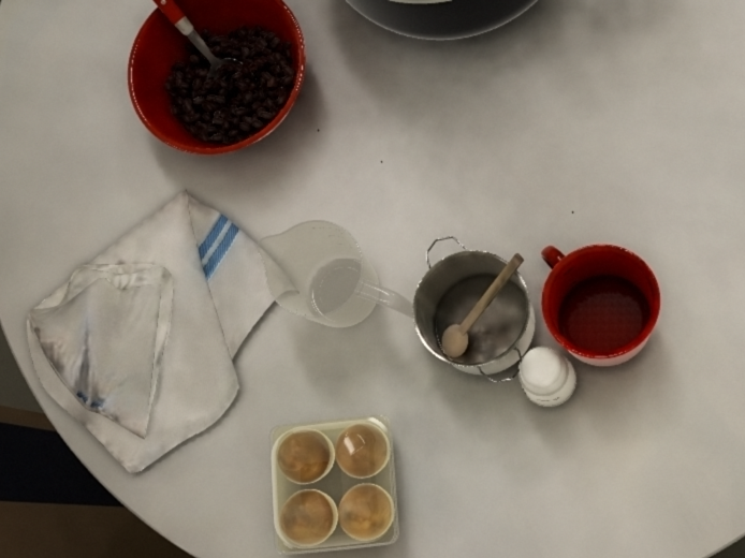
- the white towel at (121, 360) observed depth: 0.99 m
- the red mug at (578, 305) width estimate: 0.09 m
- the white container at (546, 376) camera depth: 0.87 m
